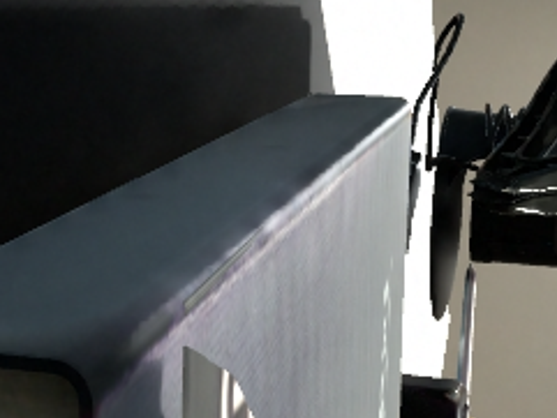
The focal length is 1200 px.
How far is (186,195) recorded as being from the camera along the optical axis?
155mm

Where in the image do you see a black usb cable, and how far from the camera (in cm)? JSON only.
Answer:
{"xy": [414, 178], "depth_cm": 45.7}

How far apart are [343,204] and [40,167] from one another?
57 millimetres

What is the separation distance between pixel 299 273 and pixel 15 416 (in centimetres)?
5.7

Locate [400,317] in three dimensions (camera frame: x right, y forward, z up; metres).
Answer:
(0.029, 0.290, -0.026)

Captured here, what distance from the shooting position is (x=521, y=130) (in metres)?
0.35

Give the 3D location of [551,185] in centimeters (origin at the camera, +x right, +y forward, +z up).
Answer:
(7.1, 32.2, 0.6)

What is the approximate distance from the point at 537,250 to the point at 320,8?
318 mm

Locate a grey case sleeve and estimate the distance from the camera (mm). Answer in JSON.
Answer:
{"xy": [308, 153], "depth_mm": 192}

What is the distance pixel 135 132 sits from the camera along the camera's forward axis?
18.8 centimetres

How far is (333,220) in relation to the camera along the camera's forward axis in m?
0.19

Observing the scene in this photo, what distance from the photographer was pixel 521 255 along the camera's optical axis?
606 millimetres

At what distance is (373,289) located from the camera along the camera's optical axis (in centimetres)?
23.8

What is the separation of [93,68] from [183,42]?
0.04 m

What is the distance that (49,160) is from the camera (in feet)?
0.52

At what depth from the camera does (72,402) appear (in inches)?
4.46
